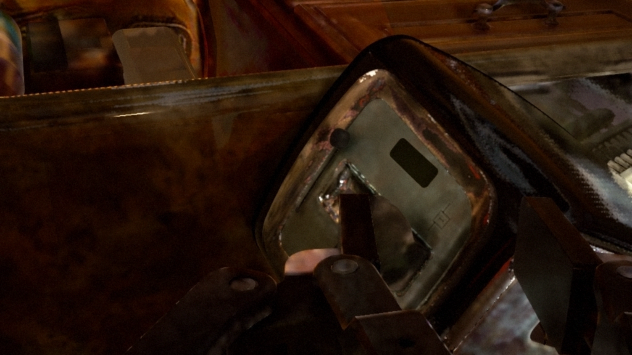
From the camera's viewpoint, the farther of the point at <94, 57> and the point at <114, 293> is the point at <94, 57>.
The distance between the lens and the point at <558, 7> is 60.5 cm.
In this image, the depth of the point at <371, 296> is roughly 11.3 cm.
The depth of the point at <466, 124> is 33.1 cm.
